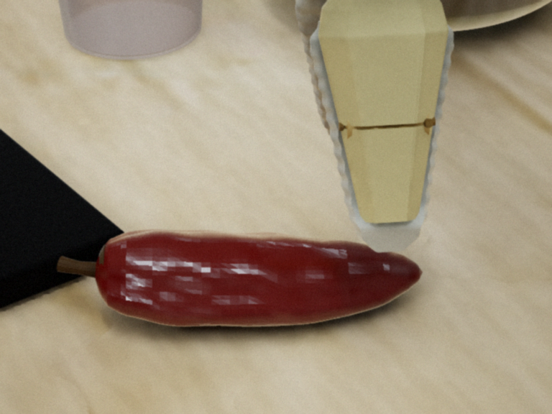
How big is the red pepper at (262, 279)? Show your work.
True size ≈ 13.5 cm
Edges: (84, 275), (415, 283)
Size in pixels = sqrt((415 - 84)^2 + (283 - 275)^2) = 331 px
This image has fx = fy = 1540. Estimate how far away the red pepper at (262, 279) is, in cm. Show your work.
Depth = focal length * true size / size in pixels = 1540 * 13.5 / 331 = 62.8 cm
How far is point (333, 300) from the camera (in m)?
0.613
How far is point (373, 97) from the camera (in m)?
0.552
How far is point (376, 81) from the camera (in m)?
0.550
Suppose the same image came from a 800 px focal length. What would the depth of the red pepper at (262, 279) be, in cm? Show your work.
Depth = focal length * true size / size in pixels = 800 * 13.5 / 331 = 32.6 cm
